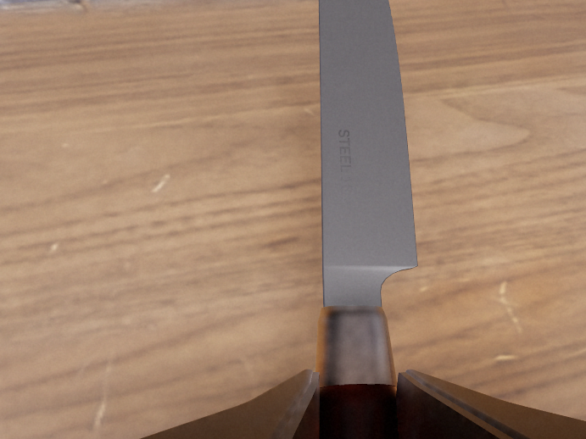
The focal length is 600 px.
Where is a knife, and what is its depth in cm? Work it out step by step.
Location: (372, 147)
Opposite edges: (321, 236), (415, 236)
Size in pixels = 415 - 321 = 94 px
True size ≈ 1.8 cm
Depth = focal length · true size / size in pixels = 600 · 1.8 / 94 = 11.5 cm
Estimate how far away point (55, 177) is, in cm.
21.8
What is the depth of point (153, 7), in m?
0.262
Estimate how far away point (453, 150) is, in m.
0.246
